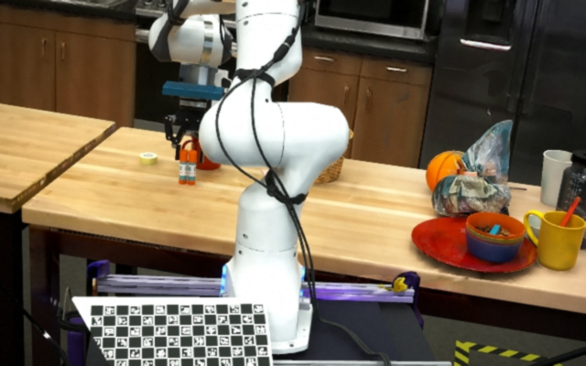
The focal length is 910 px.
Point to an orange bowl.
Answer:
(519, 231)

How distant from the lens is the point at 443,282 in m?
1.829

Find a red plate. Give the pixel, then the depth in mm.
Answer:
[438,238], 1955 mm

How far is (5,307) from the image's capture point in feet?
6.950

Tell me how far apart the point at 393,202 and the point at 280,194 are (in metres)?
0.683

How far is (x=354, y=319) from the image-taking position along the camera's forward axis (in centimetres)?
167.2

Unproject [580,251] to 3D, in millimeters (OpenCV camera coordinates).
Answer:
(628, 149, 1980)

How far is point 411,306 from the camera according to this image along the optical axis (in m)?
1.803

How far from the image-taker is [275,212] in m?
1.524

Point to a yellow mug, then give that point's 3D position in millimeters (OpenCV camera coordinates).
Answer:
(556, 238), at (535, 112, 1843)

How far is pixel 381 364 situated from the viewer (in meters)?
1.488

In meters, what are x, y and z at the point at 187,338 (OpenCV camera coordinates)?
(-0.168, 0.246, 1.438)

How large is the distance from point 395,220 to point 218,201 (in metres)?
0.403

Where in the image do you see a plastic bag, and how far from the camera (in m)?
(480,185), 2.021 m

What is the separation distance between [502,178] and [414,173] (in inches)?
9.20

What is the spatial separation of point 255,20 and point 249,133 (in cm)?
19.5

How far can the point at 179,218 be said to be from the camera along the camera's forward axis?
1965mm

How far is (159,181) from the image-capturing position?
84.71 inches

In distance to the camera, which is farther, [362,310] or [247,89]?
[362,310]

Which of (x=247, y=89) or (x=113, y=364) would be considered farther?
(x=247, y=89)

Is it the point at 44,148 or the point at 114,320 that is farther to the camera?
the point at 44,148

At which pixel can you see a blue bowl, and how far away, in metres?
[487,250], 1.848 metres
